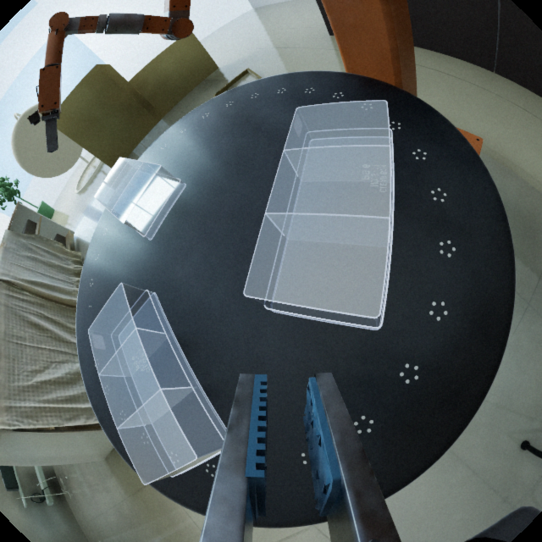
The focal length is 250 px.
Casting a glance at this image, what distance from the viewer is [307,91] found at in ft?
1.03

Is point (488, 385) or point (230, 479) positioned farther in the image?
point (488, 385)

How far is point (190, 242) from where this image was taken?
11.79 inches

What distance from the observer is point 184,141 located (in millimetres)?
402

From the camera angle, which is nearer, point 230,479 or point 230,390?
point 230,479

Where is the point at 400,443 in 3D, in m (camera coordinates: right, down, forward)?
(0.101, 0.134, 0.143)

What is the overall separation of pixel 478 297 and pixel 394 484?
16.7 centimetres

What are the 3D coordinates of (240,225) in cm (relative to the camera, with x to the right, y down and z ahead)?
(-3.4, -5.1, 27.4)

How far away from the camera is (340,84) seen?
0.29m

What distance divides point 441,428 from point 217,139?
0.46 meters

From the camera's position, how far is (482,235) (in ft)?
0.54

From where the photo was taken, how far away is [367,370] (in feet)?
0.57

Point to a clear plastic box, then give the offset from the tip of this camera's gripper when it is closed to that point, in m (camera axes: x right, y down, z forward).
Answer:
(318, 199), offset (0.031, -0.100, 0.099)

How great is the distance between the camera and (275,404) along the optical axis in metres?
0.20

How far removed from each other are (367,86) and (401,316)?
315mm

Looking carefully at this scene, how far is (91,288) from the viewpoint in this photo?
0.39 meters

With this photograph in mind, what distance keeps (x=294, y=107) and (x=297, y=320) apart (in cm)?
29.9

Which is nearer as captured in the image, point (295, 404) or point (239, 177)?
point (295, 404)
